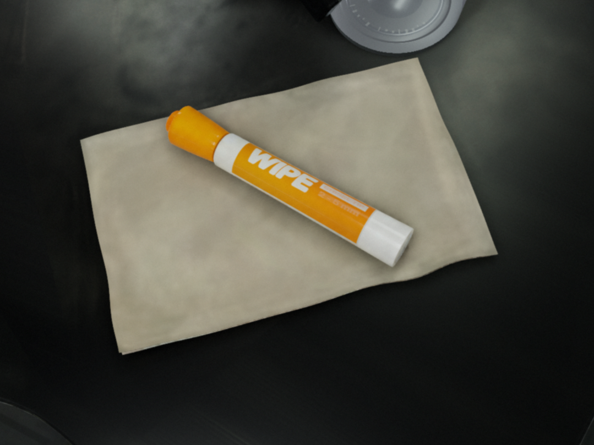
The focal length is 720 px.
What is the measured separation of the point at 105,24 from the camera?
0.364 m

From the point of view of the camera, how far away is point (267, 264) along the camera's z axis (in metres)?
0.309

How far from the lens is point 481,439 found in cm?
28.0

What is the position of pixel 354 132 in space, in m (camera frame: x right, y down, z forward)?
(0.027, -0.042, 0.332)

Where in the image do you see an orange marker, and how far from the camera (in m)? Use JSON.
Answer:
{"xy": [272, 179], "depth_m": 0.306}

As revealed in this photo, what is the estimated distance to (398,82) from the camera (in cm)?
34.1

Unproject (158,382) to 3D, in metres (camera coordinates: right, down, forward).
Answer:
(-0.056, 0.065, 0.295)

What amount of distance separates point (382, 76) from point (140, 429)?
0.631 feet

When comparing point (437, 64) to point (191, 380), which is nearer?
point (191, 380)

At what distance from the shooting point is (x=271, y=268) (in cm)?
30.9

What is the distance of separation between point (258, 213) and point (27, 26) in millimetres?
161

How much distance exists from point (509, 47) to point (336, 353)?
6.86 inches

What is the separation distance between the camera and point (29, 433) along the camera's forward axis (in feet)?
4.156

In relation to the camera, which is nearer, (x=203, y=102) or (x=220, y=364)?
(x=220, y=364)

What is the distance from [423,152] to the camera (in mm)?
325

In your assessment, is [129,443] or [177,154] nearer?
[129,443]

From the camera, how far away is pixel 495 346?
293mm

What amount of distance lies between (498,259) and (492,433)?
73 millimetres
